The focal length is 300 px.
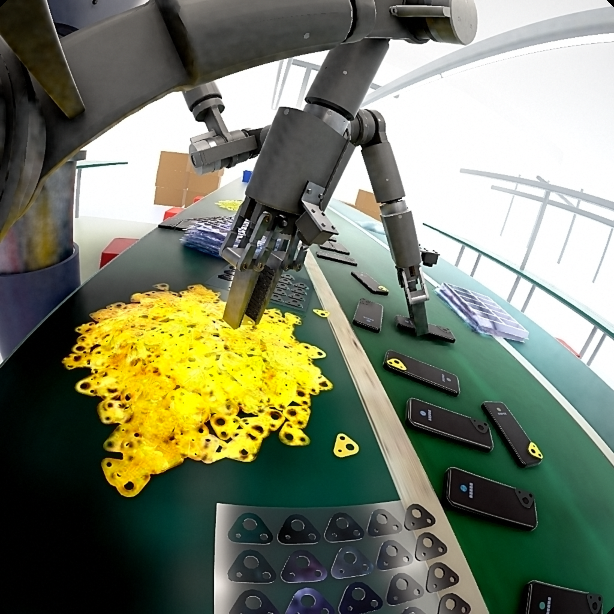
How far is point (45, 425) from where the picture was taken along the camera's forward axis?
0.519 ft

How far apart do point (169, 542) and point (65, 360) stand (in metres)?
0.207

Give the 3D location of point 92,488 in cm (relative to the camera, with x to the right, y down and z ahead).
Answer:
(-14.6, 12.3, 13.6)

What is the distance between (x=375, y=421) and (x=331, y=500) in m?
0.106

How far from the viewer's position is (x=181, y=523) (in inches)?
5.59

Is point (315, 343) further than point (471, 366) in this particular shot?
No

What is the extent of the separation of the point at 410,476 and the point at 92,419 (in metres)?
0.274

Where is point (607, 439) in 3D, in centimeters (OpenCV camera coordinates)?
(53.6, 23.7, 29.1)

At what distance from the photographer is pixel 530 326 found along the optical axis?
0.763 metres

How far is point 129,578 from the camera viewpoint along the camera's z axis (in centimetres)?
9.5

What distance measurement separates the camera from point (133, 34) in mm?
76

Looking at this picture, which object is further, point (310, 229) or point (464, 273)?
point (464, 273)

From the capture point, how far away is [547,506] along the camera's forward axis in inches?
7.35

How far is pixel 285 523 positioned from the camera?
0.160 m

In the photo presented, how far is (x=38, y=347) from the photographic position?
22.2 cm

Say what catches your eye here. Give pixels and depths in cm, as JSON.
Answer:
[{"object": "black rectangular slab", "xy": [457, 484], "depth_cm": 20.8}]

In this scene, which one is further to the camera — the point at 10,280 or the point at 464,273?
the point at 464,273

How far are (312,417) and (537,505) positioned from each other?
10.48 inches
